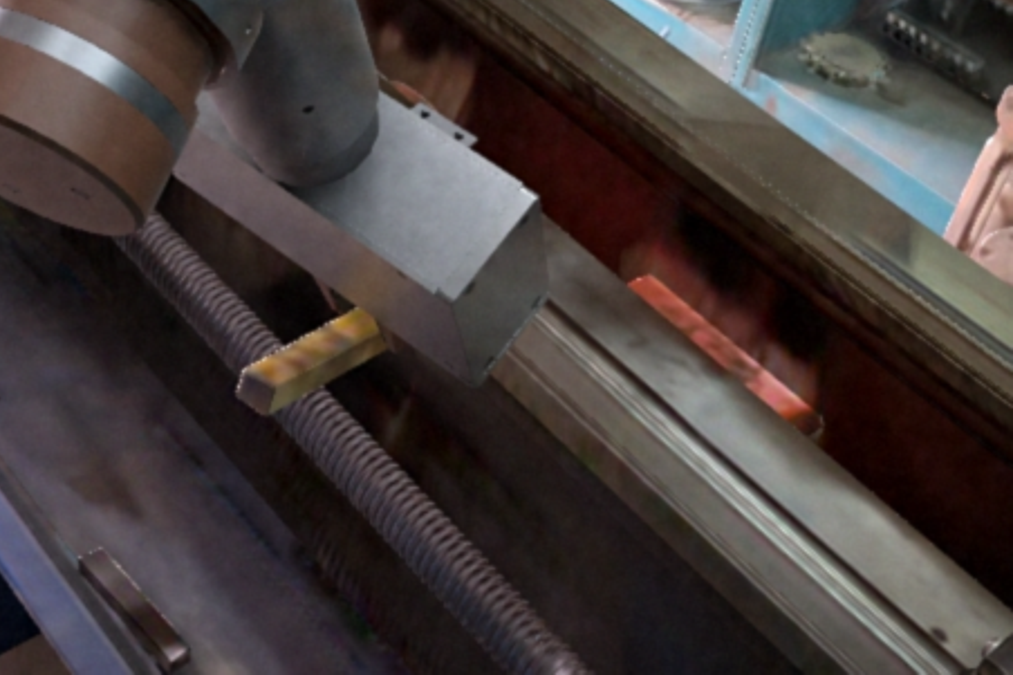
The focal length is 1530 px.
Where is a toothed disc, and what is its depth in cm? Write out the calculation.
Pixel: (848, 70)
Endpoints: (812, 42), (879, 76)
Apparent size = √((879 - 812)² + (76 - 42)²) = 75 px
Actual size ≈ 8.9 cm
Depth = focal length · actual size / apparent size = 1530 · 8.9 / 75 = 181.6 cm
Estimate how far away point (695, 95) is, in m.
0.94
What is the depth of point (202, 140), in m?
0.49
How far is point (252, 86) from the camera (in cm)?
40.5
